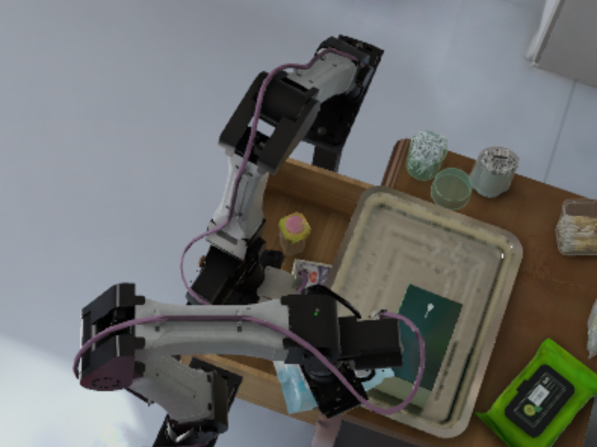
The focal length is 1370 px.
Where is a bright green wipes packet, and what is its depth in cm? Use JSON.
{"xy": [522, 422], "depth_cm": 196.2}
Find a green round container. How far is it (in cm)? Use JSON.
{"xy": [445, 188], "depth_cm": 215.3}
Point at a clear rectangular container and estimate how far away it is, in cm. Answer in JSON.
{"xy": [590, 212], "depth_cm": 208.4}
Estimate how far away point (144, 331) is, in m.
1.575
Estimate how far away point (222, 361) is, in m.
2.145
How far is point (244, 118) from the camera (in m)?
1.873
